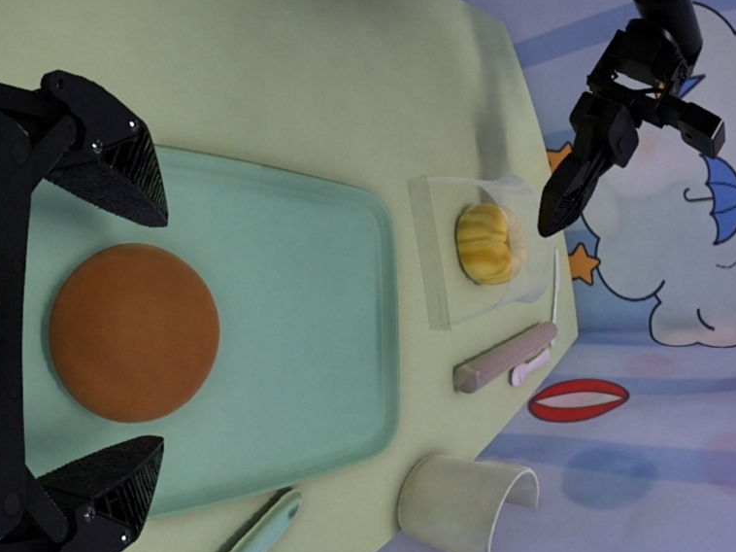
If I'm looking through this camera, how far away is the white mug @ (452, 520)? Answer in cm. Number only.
31.4

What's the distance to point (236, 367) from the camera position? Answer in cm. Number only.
26.0

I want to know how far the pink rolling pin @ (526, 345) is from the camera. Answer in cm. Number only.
51.0

